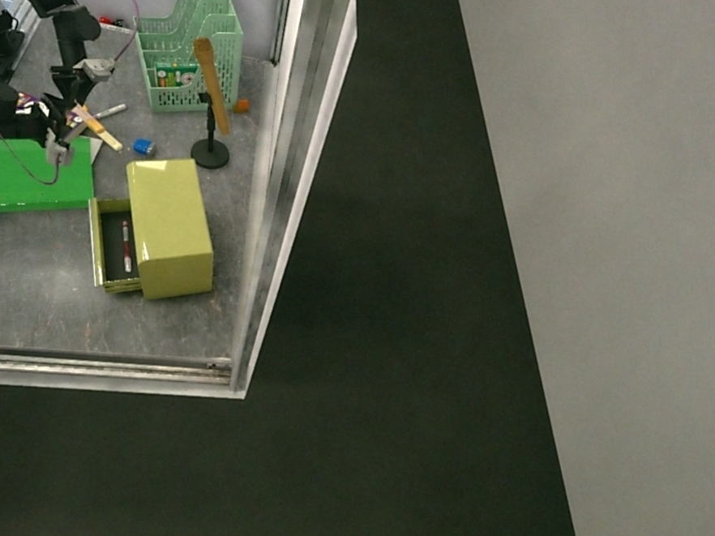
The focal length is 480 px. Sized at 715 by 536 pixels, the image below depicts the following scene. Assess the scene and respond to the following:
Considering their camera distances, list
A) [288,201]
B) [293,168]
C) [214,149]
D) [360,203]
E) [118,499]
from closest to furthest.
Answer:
1. [293,168]
2. [288,201]
3. [214,149]
4. [118,499]
5. [360,203]

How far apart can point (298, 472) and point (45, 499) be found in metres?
0.81

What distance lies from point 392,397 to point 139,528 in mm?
1016

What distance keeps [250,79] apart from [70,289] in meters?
0.92

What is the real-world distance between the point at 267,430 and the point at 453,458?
767mm

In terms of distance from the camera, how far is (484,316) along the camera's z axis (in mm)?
2353

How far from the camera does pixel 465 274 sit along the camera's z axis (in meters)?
2.45

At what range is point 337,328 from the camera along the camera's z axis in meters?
2.10

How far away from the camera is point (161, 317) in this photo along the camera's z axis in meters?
1.14

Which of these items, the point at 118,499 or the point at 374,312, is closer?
the point at 118,499

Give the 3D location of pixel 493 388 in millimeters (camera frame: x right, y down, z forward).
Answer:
(617, 547, 2169)

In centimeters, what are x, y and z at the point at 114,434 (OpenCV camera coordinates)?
(-84.3, 57.7, 166.3)

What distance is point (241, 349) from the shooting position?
3.001 ft

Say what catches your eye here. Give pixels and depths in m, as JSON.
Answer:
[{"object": "yellow green drawer cabinet", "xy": [161, 211], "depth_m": 1.070}, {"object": "black microphone stand", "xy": [213, 148], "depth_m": 1.409}]

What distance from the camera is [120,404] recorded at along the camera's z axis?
171.4 centimetres

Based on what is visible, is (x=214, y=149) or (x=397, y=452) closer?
(x=214, y=149)

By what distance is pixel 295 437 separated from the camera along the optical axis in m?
1.83

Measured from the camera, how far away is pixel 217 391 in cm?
115.1
